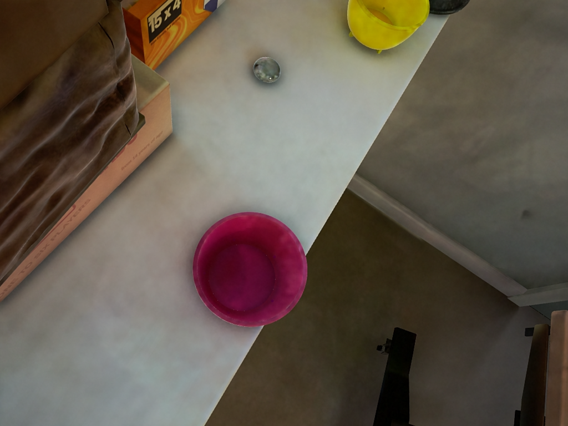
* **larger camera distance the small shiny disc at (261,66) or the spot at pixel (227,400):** the spot at pixel (227,400)
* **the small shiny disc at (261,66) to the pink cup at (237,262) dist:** 5.3in
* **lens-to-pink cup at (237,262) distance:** 9.4in
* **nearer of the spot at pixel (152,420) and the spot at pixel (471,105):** the spot at pixel (152,420)
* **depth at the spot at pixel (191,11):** 10.3in
